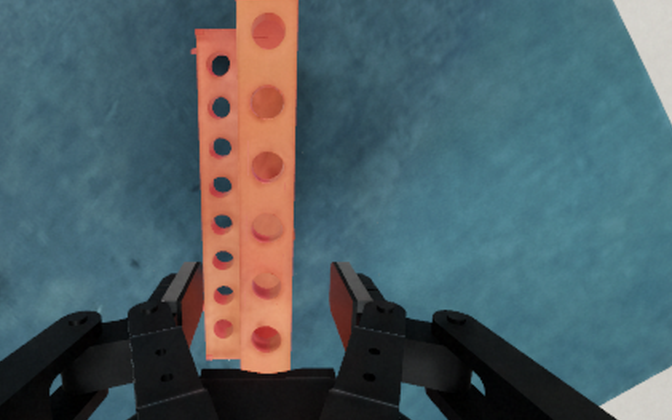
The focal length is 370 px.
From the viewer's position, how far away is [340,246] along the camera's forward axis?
0.264 meters

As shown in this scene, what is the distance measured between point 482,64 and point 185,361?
9.75 inches

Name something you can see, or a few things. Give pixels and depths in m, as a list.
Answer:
- orange holder (259,64): 0.131 m

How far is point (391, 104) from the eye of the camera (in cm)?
24.6

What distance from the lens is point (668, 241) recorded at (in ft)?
1.008

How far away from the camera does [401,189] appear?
0.858 feet

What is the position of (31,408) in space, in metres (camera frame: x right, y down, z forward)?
(-0.066, 0.043, 0.070)

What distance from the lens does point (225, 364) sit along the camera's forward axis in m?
0.269

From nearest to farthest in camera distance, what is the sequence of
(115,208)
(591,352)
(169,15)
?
(169,15), (115,208), (591,352)

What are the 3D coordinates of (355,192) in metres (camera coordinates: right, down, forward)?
(0.010, -0.012, 0.256)

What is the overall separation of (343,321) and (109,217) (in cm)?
18.5

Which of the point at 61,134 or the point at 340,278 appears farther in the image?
the point at 61,134

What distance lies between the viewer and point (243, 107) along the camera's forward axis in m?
0.133

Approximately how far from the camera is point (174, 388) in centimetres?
6.7

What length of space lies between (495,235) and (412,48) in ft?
0.457

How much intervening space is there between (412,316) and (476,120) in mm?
143

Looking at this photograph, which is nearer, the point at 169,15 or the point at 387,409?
the point at 387,409

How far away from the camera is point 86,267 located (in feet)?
0.762
